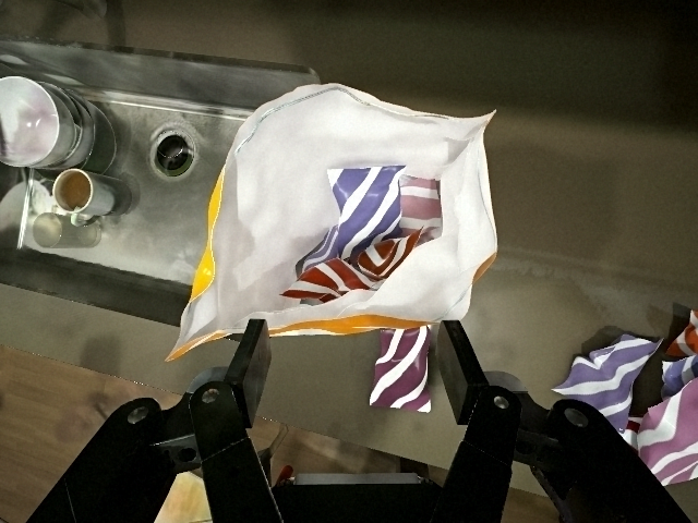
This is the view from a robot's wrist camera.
lens-to-point (233, 163) distance: 22.0 centimeters
the mug at (86, 195) distance from viewpoint: 68.0 centimeters
distance camera to point (520, 70): 42.5 centimeters
point (648, 50) observed depth: 40.3 centimeters
straight-line distance the mug at (86, 195) to the purple striped snack packet at (608, 372): 88.8 centimeters
